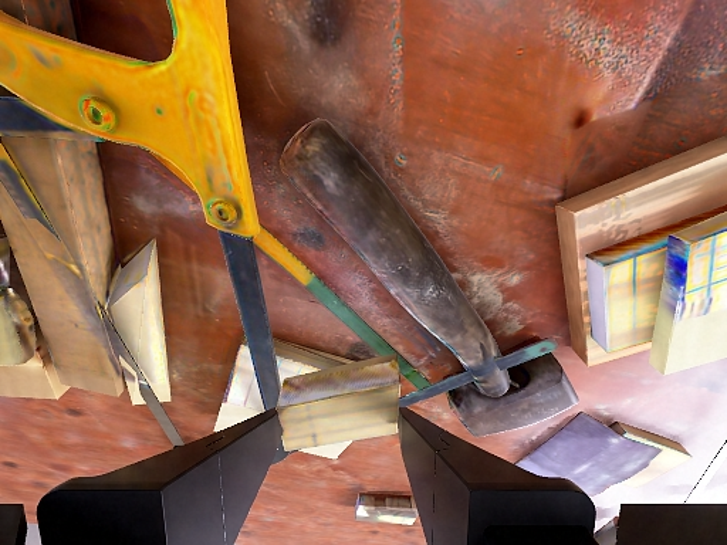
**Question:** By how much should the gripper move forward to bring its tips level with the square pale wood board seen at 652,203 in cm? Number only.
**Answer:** 3.5

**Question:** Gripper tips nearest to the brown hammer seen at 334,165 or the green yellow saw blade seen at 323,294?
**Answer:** green yellow saw blade

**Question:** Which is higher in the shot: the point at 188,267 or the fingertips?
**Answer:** the point at 188,267

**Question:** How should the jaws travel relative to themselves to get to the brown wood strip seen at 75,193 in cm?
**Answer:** left by 14.4, up by 10.7, forward by 2.9

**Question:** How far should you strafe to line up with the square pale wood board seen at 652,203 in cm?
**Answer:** right by 16.9

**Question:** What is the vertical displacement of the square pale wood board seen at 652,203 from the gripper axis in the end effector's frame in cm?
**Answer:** up by 10.3

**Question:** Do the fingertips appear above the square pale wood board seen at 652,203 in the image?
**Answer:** no

